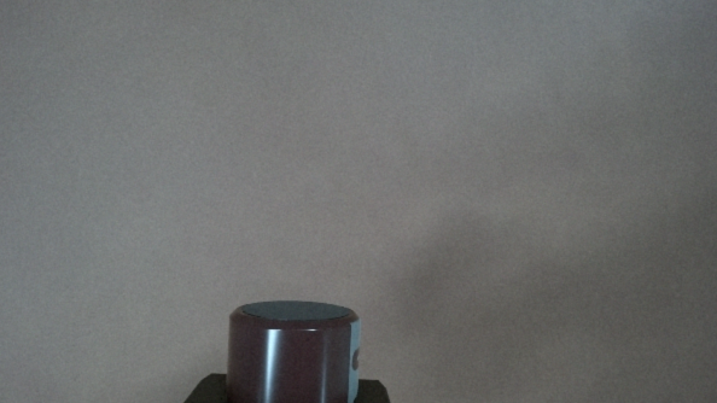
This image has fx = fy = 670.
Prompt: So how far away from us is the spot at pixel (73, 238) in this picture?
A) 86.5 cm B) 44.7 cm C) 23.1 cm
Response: C

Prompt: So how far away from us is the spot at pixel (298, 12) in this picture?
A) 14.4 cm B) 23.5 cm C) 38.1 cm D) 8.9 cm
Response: B

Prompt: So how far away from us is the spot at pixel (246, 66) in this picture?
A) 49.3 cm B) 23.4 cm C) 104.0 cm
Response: B

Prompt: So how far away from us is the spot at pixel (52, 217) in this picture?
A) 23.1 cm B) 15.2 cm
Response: A

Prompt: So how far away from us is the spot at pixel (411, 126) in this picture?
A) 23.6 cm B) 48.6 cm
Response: A

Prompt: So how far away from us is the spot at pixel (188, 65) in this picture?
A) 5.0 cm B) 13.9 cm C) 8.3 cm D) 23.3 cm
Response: D

